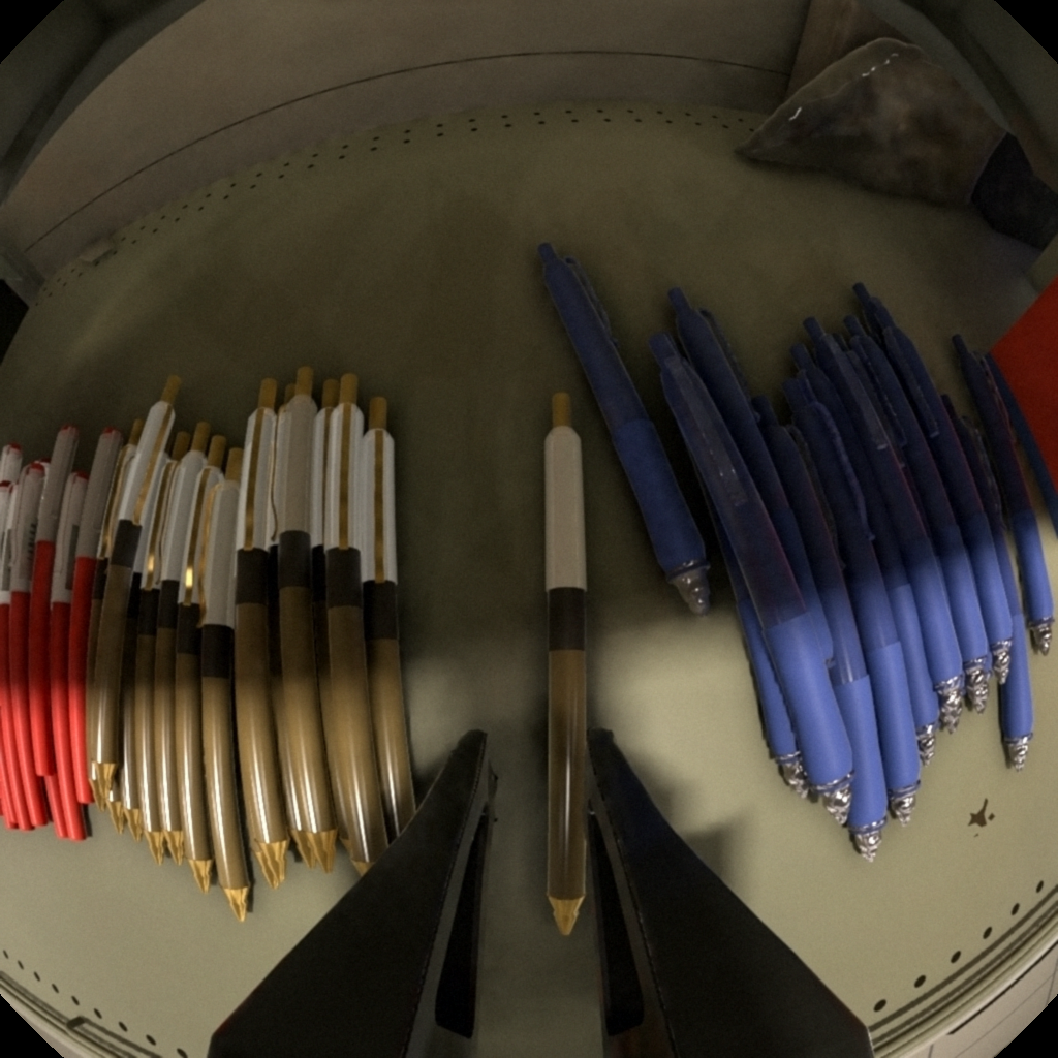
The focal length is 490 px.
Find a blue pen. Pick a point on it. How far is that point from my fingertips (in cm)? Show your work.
Where the fingertips would meet: pixel (536, 749), depth ≈ 9.3 cm
Blue pen: pixel (678, 523), depth ≈ 11.7 cm
Ahead = object depth − fingertip depth = 11.7 − 9.3 = 2.4 cm
Right of the fingertips ≈ 3.6 cm
Down from the fingertips ≈ -4.7 cm
Straight-line distance = √(ahead² + right² + down²) = √(2.4² + 3.6² + (-4.7)²) = 6.4 cm
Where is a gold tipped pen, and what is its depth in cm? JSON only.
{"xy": [561, 647], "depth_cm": 11.0}
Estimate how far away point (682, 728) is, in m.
0.110
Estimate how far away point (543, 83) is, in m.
0.215
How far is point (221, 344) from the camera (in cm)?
16.3
